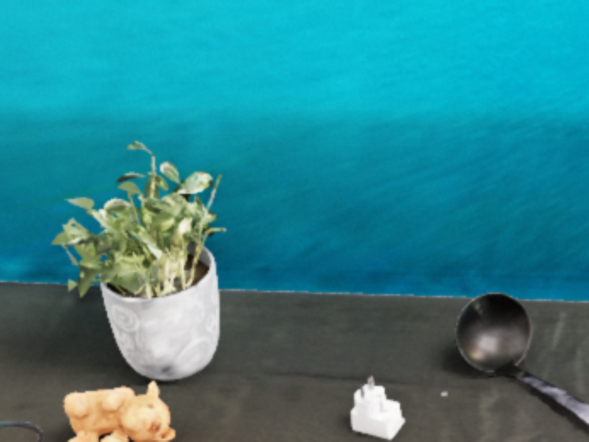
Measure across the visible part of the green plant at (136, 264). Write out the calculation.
Actual span ≈ 15.8 cm
Edge pixels: (71, 260), (216, 270)
Span in pixels = √((216 − 71)² + (270 − 260)²) = 145 px
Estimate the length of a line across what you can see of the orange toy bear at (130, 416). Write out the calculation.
Actual span ≈ 10.5 cm
Edge pixels: (73, 429), (168, 408)
Span in pixels = √((168 − 73)² + (429 − 408)²) = 97 px
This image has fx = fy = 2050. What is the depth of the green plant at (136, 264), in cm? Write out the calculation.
Distance = focal length × actual span ÷ span in pixels = 2050 × 15.8 ÷ 145 = 223.4 cm
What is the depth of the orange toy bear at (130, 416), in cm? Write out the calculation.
Distance = focal length × actual span ÷ span in pixels = 2050 × 10.5 ÷ 97 = 221.9 cm
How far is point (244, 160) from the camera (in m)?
2.301
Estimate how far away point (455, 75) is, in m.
2.159
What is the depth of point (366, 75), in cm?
218.1
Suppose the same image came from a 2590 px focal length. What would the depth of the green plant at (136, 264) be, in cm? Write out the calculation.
Distance = focal length × actual span ÷ span in pixels = 2590 × 15.8 ÷ 145 = 282.2 cm
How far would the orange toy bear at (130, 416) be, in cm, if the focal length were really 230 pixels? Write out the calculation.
Distance = focal length × actual span ÷ span in pixels = 230 × 10.5 ÷ 97 = 24.9 cm
